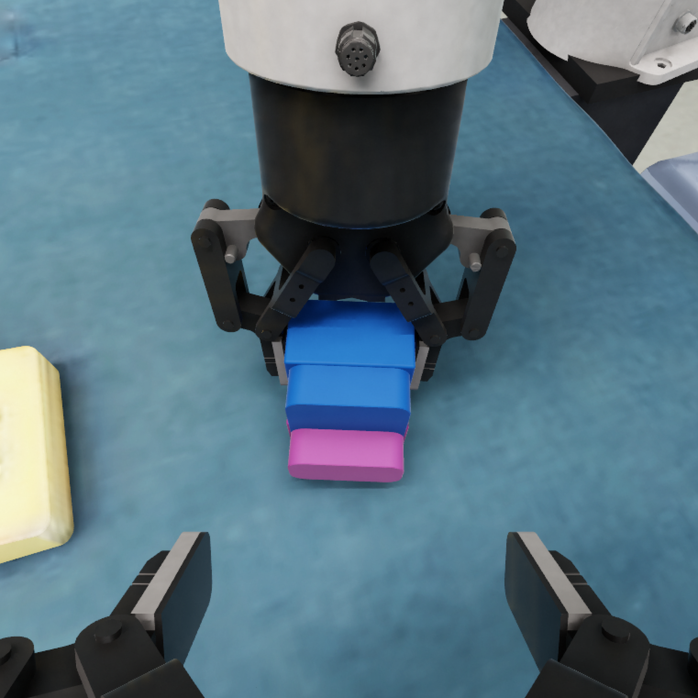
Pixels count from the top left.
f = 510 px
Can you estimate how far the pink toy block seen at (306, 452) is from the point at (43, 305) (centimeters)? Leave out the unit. 22.4
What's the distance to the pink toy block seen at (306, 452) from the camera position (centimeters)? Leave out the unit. 25.1
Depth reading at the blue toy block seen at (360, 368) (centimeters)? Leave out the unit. 24.0
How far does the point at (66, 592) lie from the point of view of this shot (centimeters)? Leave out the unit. 25.8
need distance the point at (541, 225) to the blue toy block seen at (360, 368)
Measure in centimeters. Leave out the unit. 23.2
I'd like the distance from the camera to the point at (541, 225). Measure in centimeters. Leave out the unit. 38.9
